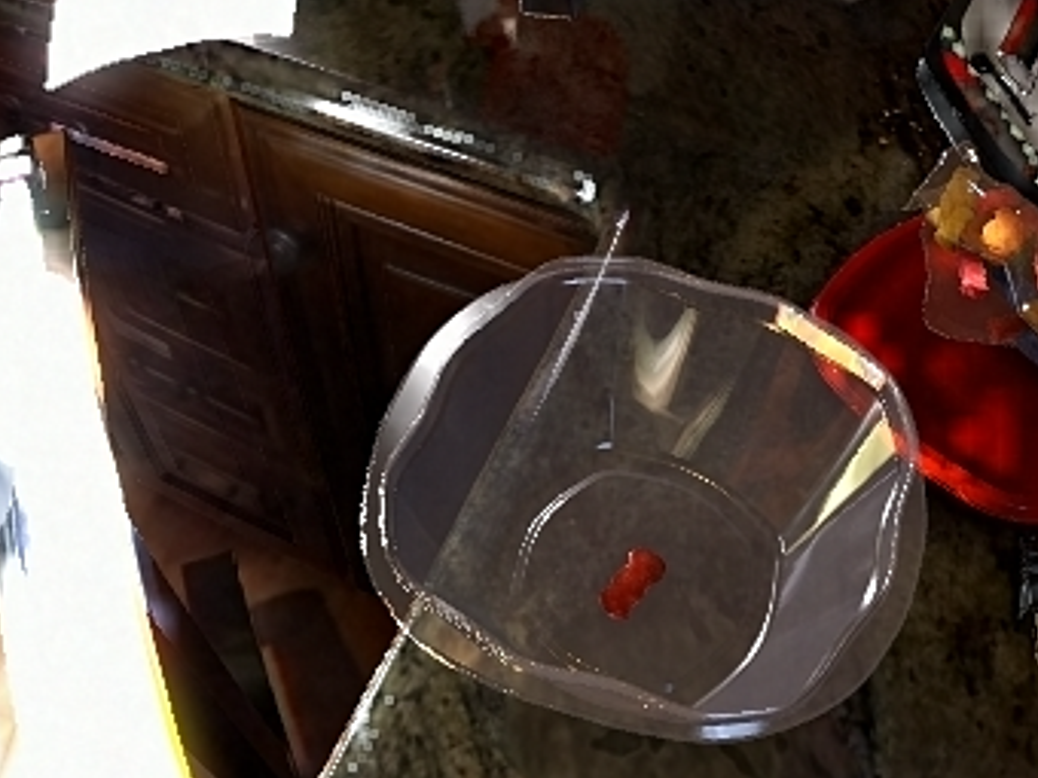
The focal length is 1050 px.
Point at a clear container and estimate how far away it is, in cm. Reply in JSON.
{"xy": [544, 401], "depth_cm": 39.4}
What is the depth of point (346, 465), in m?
0.92
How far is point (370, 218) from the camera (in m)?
0.66
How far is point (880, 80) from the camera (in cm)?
60.3
